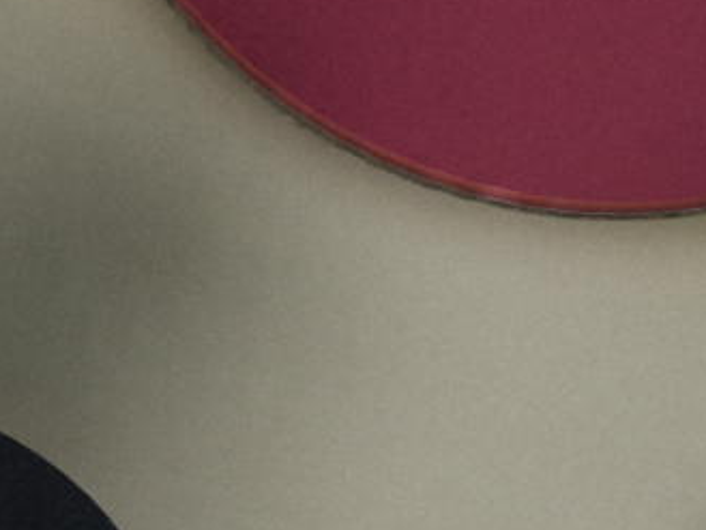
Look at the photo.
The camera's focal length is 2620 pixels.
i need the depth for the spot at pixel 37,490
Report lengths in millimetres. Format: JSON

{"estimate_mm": 46}

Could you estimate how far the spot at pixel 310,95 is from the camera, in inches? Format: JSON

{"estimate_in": 8.0}

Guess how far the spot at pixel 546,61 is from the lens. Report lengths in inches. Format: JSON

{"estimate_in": 8.0}

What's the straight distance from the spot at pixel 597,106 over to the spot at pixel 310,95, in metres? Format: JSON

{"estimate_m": 0.022}

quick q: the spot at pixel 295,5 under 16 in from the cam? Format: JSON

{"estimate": true}

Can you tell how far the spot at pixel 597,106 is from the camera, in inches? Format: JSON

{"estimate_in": 8.0}

